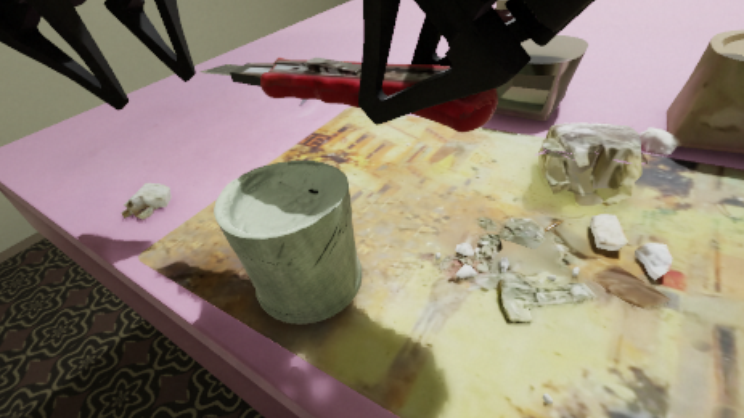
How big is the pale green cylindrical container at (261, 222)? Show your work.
Physical span ≈ 10.9 cm
Opposite edges: (275, 162), (300, 324)
Span in the image = √((300 − 275)² + (324 − 162)²) = 164 px
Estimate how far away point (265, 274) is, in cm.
21.3
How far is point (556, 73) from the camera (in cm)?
36.8
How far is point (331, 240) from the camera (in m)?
0.208
